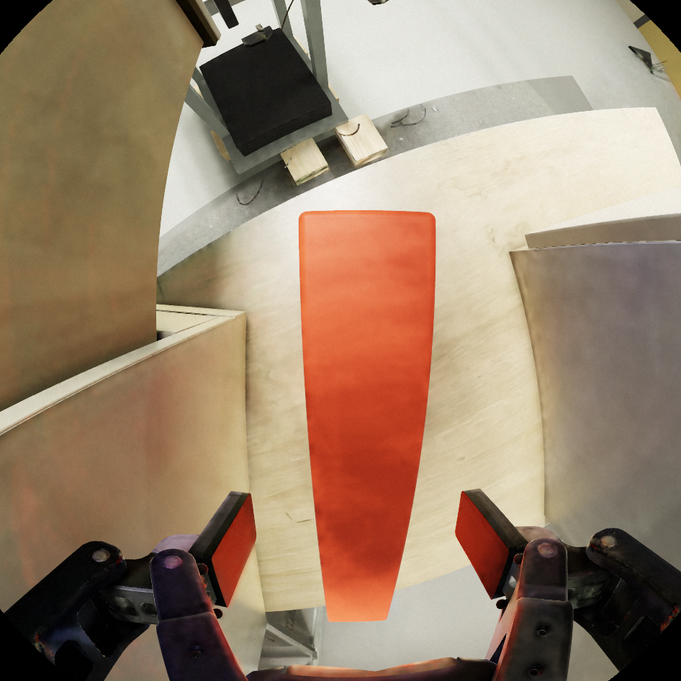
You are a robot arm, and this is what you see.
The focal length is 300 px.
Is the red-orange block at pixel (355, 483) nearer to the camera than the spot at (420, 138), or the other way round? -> The red-orange block at pixel (355, 483), by the look of it.
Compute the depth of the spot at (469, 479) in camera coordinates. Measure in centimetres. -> The camera is 36.6 centimetres from the spot at (469, 479).
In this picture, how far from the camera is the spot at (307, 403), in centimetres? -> Roughly 10.9 centimetres.
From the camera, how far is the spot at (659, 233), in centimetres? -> Around 9.8 centimetres.
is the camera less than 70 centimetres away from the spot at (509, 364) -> yes
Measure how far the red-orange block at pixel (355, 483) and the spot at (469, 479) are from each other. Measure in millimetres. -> Around 331 millimetres.
